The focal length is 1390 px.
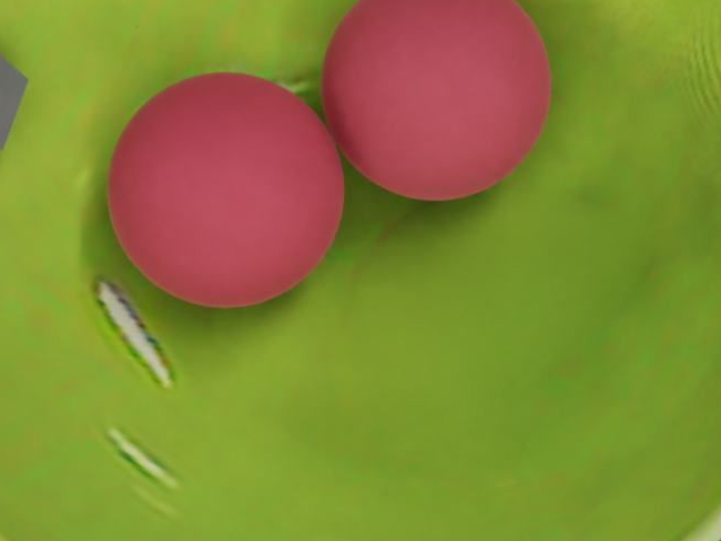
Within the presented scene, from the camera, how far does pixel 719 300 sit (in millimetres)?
225

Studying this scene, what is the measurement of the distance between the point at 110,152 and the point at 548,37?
8.2 cm

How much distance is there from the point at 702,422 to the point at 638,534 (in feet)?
0.074

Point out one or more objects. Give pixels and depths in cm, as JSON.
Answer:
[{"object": "red ping pong ball", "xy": [444, 89], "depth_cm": 21.9}]

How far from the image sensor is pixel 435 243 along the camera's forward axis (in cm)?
25.0

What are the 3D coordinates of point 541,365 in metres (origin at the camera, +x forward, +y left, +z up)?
(0.239, -0.031, -0.016)

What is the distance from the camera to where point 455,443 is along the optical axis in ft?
0.773

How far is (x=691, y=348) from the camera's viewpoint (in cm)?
22.6

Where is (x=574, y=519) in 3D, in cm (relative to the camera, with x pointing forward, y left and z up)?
(21.7, -3.3, -3.9)

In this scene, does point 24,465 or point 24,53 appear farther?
point 24,53

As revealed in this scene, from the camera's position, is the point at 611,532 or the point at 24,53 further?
the point at 24,53

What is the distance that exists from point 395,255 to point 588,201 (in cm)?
3.6

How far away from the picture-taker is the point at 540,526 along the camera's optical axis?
21.9 centimetres

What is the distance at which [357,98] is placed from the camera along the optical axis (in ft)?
0.736

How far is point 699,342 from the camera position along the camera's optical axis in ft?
0.738

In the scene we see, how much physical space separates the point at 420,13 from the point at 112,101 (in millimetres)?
63

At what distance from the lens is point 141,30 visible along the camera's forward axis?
0.252 meters

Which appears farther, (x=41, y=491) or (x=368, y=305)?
(x=368, y=305)
